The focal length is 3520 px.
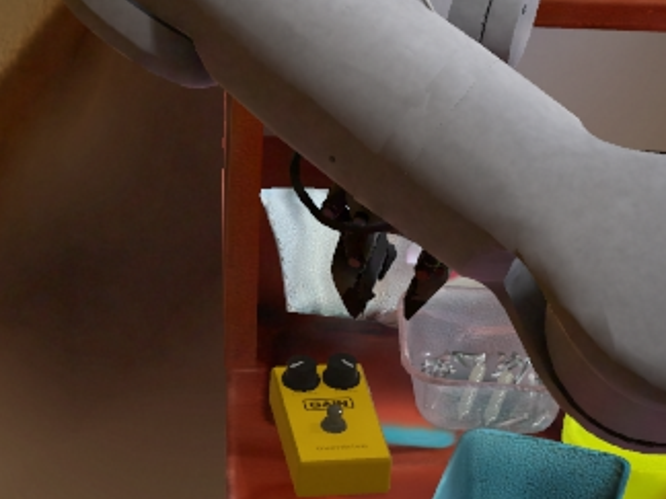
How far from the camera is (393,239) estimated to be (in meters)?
2.354

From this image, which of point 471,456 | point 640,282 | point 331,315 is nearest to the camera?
point 640,282

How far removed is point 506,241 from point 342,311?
0.729m

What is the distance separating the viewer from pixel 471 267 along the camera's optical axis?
5.326 ft

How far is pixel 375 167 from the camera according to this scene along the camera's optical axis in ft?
5.282

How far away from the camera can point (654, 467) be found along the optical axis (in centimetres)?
214.6

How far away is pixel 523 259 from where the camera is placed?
159.4 cm

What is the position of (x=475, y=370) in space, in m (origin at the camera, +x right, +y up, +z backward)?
(0.093, -0.079, -2.282)

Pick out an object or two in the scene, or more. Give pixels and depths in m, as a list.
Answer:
- small yellow pedal (334, 452): 2.163 m
- blue tub (486, 487): 2.154 m

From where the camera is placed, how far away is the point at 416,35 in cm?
161.3

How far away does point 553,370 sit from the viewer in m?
1.653

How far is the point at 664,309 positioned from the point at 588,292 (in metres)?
0.034

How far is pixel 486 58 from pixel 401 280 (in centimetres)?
72.3

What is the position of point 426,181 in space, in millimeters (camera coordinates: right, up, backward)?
(43, 31, -1603)

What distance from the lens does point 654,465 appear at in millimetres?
2148

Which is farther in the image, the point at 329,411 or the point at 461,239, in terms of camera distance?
the point at 329,411

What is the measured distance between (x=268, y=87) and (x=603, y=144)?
15.6 cm

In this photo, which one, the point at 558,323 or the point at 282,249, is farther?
the point at 282,249
